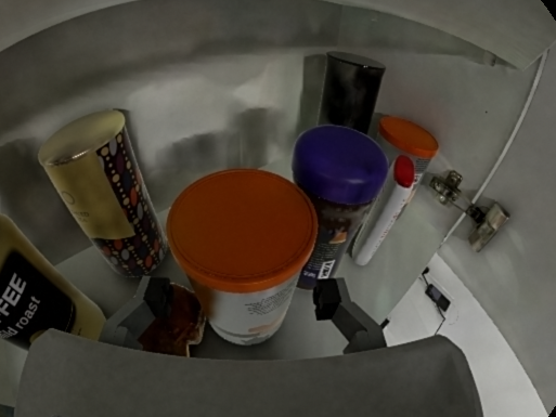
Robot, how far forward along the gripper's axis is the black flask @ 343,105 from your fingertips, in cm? 18.5 cm
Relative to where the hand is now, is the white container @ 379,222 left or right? right
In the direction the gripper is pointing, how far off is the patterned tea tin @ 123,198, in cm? 6.5 cm
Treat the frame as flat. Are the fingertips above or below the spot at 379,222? below
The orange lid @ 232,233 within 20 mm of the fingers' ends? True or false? false
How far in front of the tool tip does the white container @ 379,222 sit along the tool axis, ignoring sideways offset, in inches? 2.9 in
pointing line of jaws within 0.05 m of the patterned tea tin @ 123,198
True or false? false
